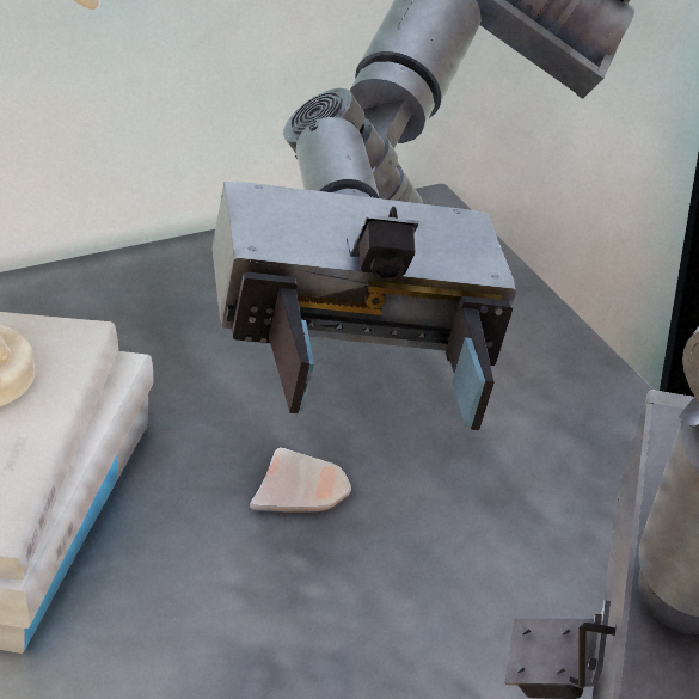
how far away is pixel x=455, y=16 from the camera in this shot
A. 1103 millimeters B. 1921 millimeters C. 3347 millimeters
A. 1103 millimeters
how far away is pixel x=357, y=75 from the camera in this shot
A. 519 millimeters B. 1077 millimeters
B. 1077 millimeters
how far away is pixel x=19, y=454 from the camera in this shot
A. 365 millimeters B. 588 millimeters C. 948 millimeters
C. 948 millimeters
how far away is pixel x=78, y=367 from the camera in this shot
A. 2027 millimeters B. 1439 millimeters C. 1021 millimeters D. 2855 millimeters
C. 1021 millimeters
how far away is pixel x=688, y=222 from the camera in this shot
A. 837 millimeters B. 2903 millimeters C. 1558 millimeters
C. 1558 millimeters
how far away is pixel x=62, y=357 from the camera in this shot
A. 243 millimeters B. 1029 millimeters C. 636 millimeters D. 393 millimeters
B. 1029 millimeters
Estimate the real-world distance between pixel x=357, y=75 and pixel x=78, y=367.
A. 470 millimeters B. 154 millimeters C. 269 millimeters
C. 269 millimeters
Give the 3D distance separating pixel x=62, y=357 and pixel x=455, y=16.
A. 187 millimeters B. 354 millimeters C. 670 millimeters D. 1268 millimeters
B. 354 millimeters
